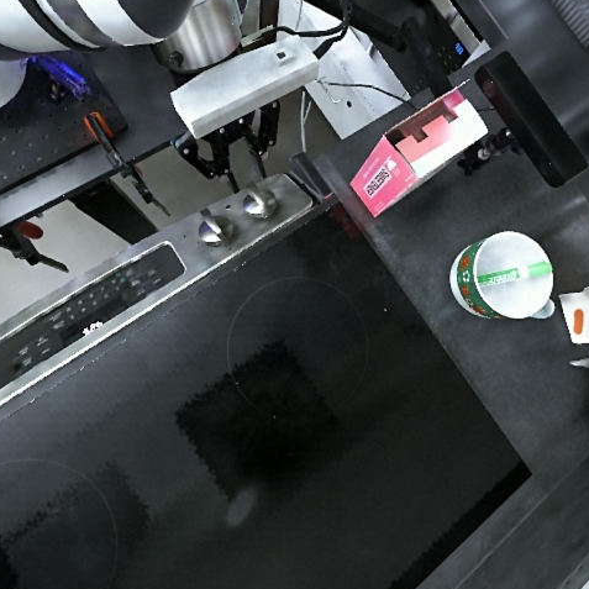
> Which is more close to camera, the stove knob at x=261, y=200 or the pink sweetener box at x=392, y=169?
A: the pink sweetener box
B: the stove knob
A
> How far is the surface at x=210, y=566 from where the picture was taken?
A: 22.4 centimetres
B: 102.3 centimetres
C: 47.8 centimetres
C
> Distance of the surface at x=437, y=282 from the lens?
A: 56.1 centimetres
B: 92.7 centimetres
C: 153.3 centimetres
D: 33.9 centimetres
A
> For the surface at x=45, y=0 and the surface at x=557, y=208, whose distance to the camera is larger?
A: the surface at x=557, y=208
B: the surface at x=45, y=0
A
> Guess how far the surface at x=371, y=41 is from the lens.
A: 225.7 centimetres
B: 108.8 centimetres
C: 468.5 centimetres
B
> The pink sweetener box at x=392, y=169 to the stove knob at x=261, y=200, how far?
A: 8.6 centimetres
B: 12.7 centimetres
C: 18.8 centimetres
C
